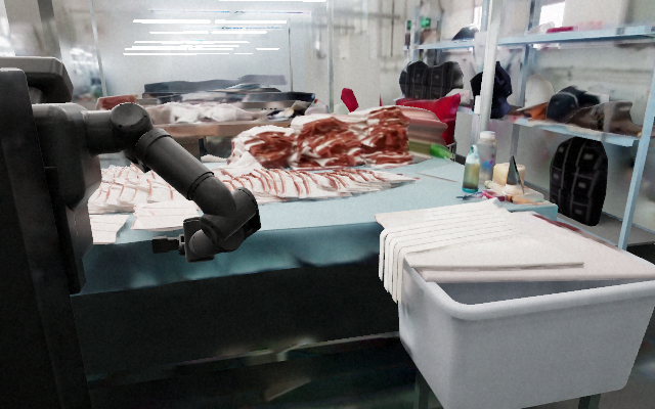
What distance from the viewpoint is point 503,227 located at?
5.223 ft

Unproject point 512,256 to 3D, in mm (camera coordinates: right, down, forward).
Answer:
(569, 159, 1388)

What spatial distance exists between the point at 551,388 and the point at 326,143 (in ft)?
5.31

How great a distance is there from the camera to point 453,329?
1252 millimetres

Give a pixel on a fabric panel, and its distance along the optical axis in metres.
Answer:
(172, 217), 1.578 metres

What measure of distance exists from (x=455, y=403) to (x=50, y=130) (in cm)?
126.4

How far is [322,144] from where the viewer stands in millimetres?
2529

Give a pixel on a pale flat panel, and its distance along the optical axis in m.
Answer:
(593, 258), 1.415 m

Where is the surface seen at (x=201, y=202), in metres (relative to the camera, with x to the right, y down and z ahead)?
(-0.278, -0.003, 0.991)

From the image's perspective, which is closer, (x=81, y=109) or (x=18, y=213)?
(x=18, y=213)

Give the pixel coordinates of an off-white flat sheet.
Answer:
[498,220]

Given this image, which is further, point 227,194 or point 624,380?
point 624,380

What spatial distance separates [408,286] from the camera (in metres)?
1.55

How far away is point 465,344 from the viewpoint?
1248 mm

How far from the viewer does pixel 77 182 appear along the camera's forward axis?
94.4 centimetres

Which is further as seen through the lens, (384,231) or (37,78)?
(384,231)

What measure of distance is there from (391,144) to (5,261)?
2.12m

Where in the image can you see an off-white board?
[546, 247]

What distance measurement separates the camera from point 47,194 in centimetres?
90.5

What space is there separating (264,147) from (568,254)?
5.227ft

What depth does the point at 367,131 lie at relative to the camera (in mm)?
2601
